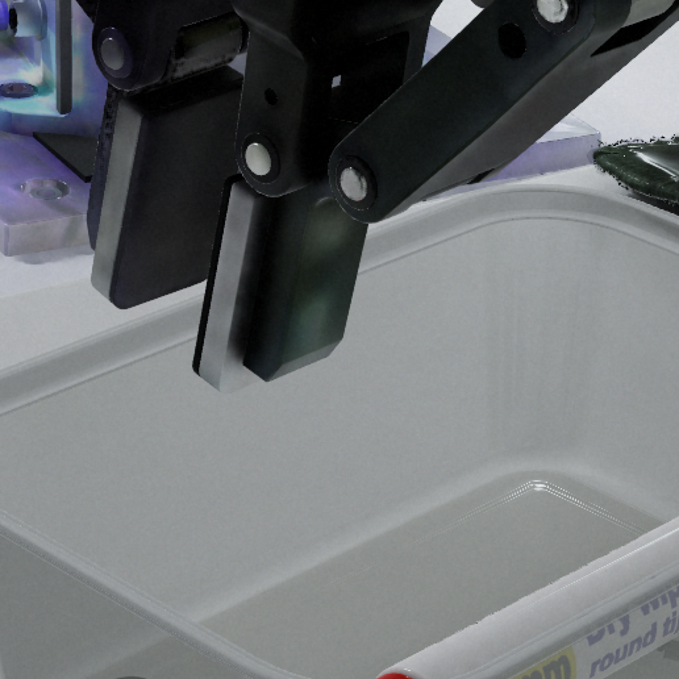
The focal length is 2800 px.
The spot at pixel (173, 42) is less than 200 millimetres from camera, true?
No
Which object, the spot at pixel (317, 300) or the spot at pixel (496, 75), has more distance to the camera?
The spot at pixel (317, 300)
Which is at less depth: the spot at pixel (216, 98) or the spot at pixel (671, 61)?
The spot at pixel (216, 98)
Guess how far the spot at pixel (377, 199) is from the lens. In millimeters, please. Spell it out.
Three hundred seventy-nine millimetres
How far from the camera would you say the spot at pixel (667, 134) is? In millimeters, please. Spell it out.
One thousand one hundred thirty millimetres
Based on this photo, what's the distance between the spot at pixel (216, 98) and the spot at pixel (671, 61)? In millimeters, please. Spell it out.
Eight hundred eleven millimetres
